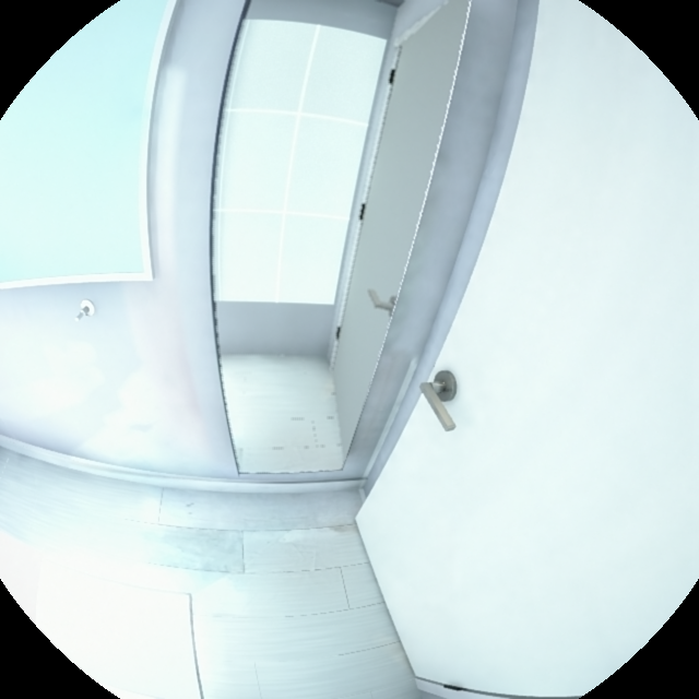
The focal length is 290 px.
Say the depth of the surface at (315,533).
Estimated at 1093 millimeters.
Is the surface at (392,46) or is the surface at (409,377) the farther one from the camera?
The surface at (409,377) lies farther out.
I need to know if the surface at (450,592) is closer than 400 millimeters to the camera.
Nope.
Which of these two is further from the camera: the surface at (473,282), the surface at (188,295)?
That's the surface at (188,295).
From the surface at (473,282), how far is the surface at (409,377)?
roughly 457 millimeters
